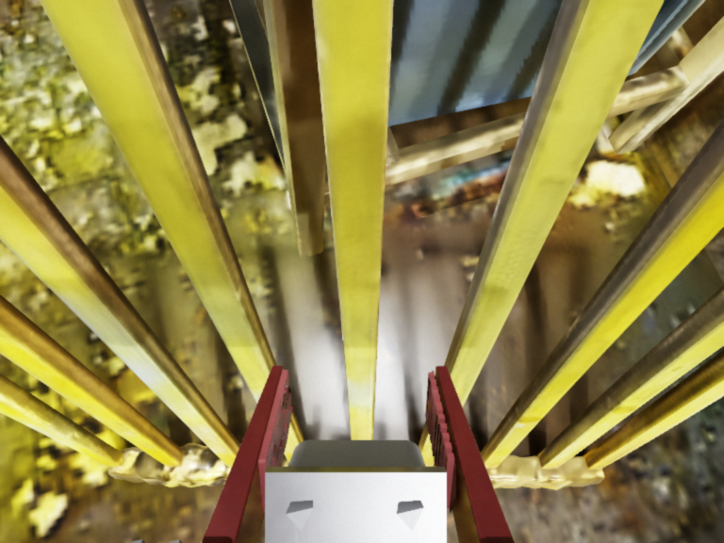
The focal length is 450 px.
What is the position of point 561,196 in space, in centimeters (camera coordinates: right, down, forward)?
(6.1, -2.3, 13.8)

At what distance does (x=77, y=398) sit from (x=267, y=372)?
0.413 feet

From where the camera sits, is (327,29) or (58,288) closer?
(327,29)

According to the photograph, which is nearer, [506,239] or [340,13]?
[340,13]

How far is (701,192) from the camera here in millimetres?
142

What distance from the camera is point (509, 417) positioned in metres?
0.334

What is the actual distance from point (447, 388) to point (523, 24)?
269 mm

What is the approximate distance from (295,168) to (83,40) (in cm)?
21.8

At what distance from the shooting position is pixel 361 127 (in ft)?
0.387

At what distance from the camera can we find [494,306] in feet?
0.622

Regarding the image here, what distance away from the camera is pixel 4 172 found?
137mm

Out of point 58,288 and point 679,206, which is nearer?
point 679,206

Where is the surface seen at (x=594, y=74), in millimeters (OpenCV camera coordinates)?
(55, -46, 106)

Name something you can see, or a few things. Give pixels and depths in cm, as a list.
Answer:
- yellow slatted rack (687, 348): 22.8 cm

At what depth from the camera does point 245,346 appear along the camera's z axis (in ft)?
0.723

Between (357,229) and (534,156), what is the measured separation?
0.058m

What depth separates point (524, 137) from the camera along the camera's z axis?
13.1cm

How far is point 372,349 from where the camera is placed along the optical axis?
222mm
